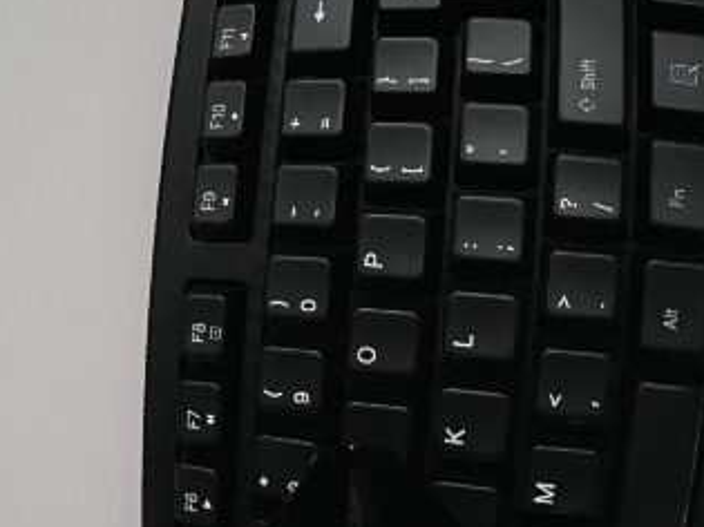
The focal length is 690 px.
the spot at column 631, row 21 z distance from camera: 5.3 inches
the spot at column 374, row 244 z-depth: 5.4 inches
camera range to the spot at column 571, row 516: 5.2 inches
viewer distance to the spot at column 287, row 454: 5.5 inches
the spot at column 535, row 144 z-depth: 5.3 inches
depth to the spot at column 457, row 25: 5.7 inches
